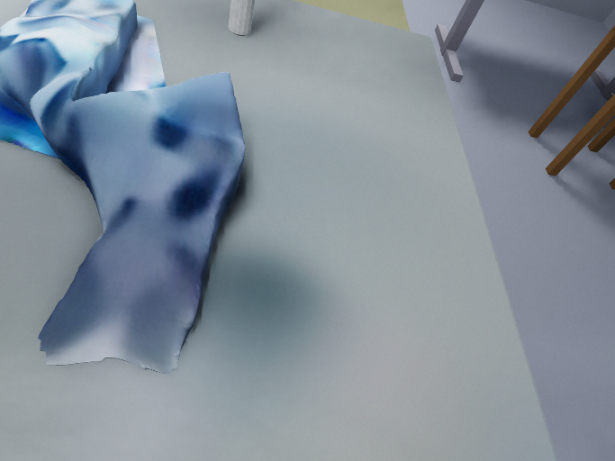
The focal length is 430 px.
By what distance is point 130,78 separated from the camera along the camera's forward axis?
0.208 metres

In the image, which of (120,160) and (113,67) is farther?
(113,67)

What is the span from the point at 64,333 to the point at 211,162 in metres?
0.074

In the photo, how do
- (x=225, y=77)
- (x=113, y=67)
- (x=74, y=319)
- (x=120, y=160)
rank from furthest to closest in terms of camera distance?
(x=113, y=67)
(x=225, y=77)
(x=120, y=160)
(x=74, y=319)

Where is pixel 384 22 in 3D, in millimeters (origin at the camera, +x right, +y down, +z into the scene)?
(65, -177, 374)

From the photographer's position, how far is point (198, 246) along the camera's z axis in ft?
0.484

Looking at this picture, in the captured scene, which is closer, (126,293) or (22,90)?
(126,293)

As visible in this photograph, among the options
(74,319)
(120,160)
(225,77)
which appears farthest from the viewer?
(225,77)

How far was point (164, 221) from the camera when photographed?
144 mm

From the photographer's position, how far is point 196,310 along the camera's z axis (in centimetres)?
13.8

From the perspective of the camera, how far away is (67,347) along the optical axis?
12.5cm

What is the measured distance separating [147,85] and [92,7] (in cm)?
5.1

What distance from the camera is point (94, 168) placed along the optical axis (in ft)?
0.492

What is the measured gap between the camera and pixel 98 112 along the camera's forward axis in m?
0.153

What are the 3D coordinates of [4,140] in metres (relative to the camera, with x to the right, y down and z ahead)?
(-0.119, -0.035, 0.166)

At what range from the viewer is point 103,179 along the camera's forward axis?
14.8 centimetres

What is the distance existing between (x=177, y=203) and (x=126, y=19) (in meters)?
0.127

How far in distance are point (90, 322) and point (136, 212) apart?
38mm

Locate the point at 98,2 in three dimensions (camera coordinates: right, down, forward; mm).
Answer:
(-106, -116, 218)

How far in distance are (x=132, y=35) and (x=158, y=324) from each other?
0.172 metres

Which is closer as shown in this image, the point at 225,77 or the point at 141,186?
the point at 141,186

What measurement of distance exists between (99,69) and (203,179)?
0.249ft

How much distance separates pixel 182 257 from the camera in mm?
142
